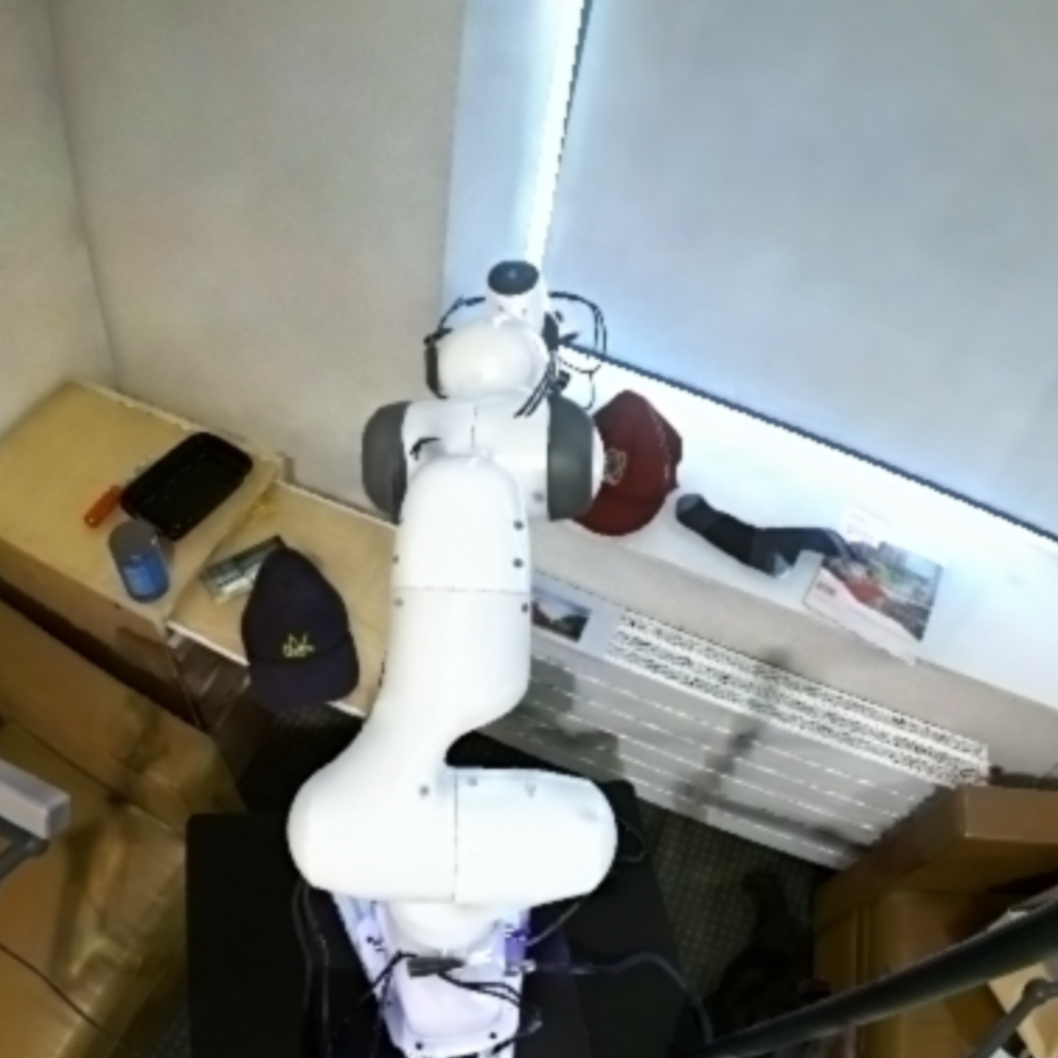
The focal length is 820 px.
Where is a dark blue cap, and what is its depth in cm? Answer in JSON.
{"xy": [307, 666], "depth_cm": 115.6}
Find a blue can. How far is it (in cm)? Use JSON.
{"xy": [144, 579], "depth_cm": 114.0}
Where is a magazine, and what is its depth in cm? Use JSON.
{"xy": [907, 579], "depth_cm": 131.9}
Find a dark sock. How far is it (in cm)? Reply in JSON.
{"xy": [764, 545], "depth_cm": 131.5}
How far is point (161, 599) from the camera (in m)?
1.189
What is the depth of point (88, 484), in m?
1.327
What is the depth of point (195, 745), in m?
1.067
